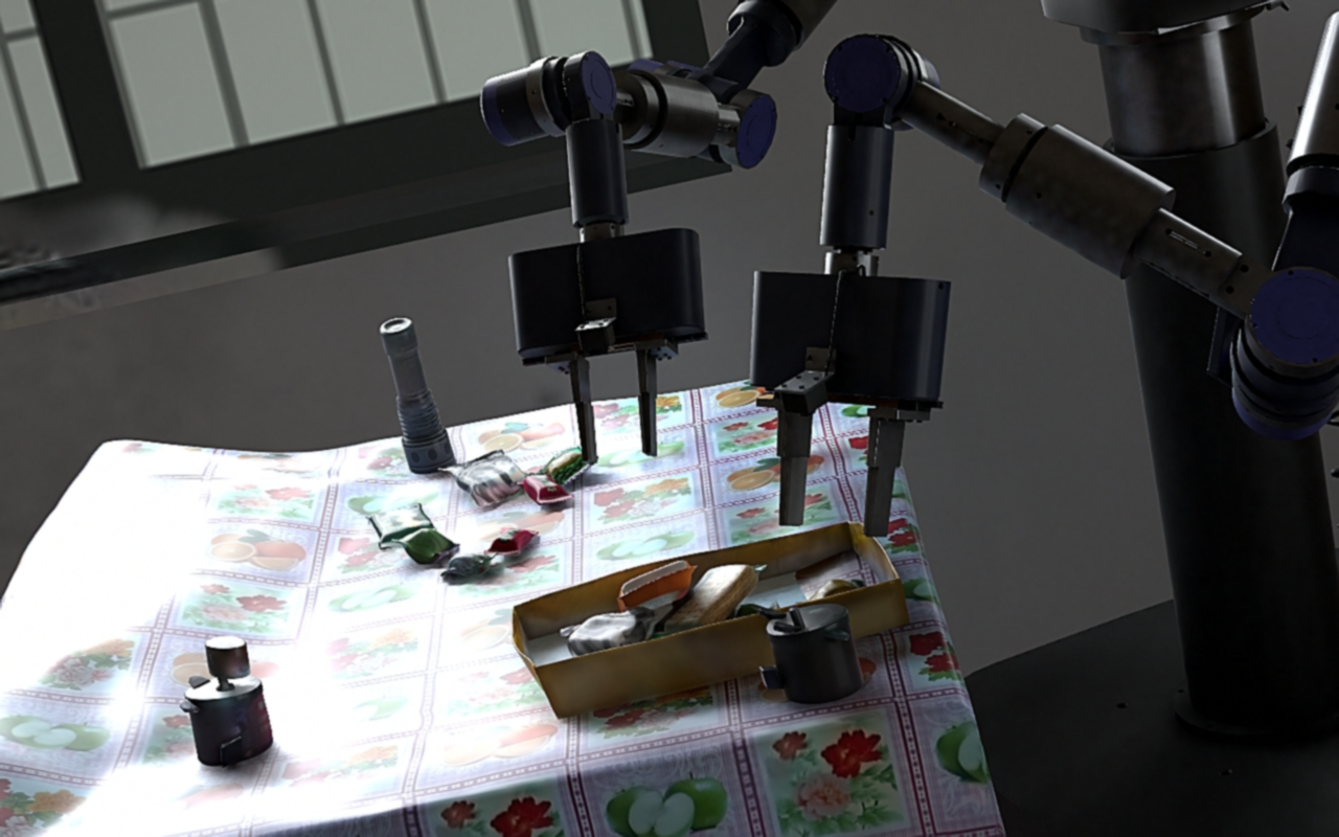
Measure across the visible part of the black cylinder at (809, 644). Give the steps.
Actual span ≈ 7.8 cm
Edge pixels: (807, 606), (813, 704)
Span in the image = √((813 - 807)² + (704 - 606)²) = 98 px
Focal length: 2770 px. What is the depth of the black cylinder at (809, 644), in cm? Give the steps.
Distance from the camera = focal length × actual span / span in the image = 2770 × 7.8 / 98 = 220.5 cm
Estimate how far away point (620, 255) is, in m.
2.270
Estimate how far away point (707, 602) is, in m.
2.210
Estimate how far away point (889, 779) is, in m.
2.042
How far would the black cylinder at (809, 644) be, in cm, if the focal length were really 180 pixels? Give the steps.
Distance from the camera = focal length × actual span / span in the image = 180 × 7.8 / 98 = 14.3 cm
